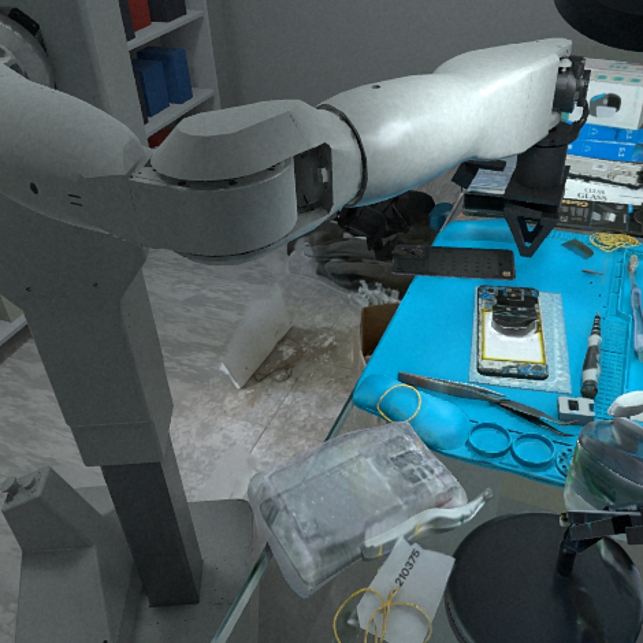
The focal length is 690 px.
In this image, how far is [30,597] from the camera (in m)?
1.533

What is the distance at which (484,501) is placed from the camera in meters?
0.626

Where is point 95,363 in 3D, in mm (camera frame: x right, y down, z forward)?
(-387, 71, 1178)

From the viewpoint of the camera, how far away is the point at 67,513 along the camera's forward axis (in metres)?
1.519

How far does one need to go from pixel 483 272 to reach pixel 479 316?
11.1cm

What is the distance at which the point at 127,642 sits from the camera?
1.598 meters

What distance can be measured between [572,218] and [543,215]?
0.695 ft

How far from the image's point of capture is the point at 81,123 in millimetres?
570

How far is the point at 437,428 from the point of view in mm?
684

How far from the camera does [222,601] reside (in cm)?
169.4

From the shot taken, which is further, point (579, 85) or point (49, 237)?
point (49, 237)

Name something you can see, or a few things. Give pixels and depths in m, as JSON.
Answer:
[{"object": "white paper tag", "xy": [401, 567], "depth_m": 0.573}, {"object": "black phone back panel", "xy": [497, 263], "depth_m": 0.936}, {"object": "black desk lamp", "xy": [515, 572], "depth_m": 0.541}]

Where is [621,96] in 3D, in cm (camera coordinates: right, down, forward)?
(49.2, -36.9, 111.3)

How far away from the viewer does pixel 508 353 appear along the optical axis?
771mm

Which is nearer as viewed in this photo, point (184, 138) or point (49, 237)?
point (184, 138)

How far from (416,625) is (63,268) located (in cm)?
77.7

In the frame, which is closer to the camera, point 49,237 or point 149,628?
point 49,237

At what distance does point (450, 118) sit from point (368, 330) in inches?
78.00
